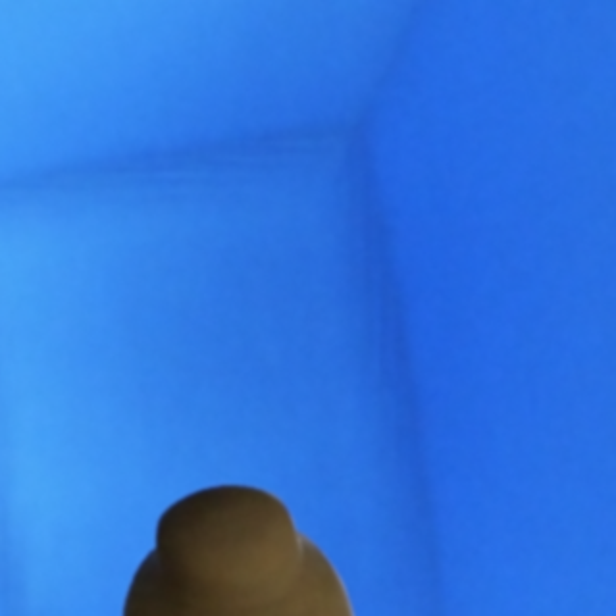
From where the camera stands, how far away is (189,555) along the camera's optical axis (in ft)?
0.26

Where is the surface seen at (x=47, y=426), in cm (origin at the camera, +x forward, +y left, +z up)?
(26.5, 10.1, -4.5)

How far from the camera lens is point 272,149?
284mm

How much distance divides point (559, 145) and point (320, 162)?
15.6 cm

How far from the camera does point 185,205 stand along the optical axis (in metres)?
0.28

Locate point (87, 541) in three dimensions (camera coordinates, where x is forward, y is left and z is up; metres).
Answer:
(0.262, 0.085, -0.091)

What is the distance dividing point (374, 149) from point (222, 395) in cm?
11.1

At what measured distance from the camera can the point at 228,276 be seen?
0.28 meters

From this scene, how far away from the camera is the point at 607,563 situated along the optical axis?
13.8cm

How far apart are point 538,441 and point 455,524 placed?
0.09 meters

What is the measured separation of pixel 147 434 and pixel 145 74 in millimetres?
133

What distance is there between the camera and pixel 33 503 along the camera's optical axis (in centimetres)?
26.1

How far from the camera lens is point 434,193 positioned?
0.22 metres

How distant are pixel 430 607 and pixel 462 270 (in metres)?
0.15

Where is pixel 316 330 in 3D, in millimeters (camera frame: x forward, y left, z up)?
(278, -3, -8)

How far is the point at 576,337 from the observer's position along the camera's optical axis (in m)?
0.14

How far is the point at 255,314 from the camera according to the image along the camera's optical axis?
0.909 feet
